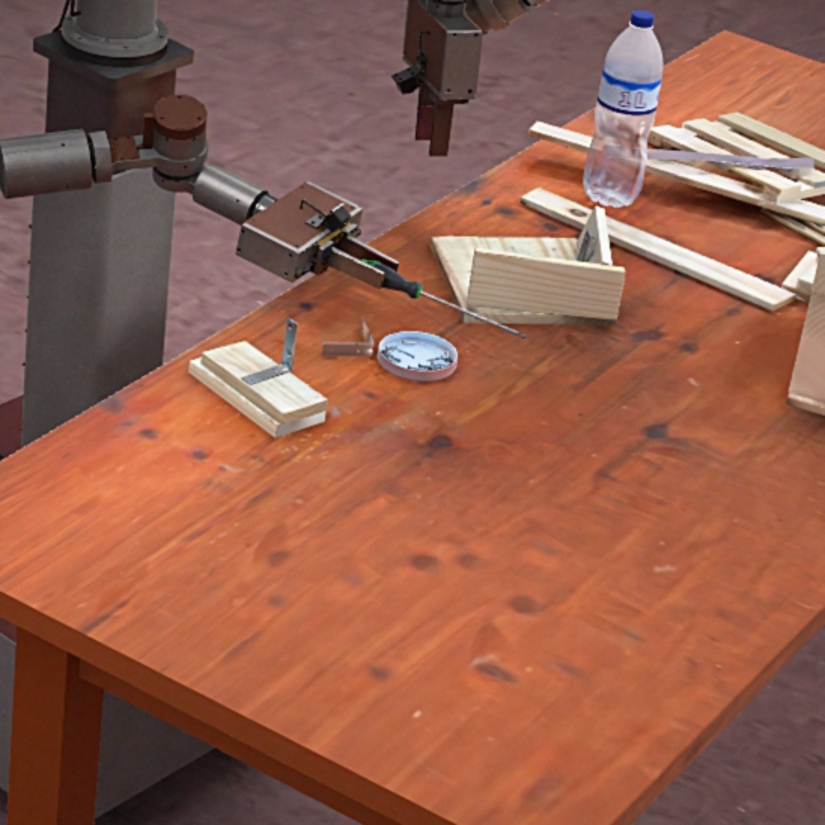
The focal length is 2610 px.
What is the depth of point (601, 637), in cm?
269.6
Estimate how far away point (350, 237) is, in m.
3.157
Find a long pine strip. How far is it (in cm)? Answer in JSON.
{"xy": [676, 172], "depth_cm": 358.2}
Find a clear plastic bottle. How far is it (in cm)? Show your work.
Location: (621, 151)
Opposite edges: (608, 206), (640, 28)
Size in pixels = √((640 − 608)² + (206 − 28)²) = 181 px
Physical size ≈ 24.8 cm
Distance = focal length × physical size ÷ size in pixels = 2610 × 24.8 ÷ 181 = 357.6 cm
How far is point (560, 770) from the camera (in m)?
2.503
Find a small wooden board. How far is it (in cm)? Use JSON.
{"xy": [199, 371], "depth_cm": 303.8}
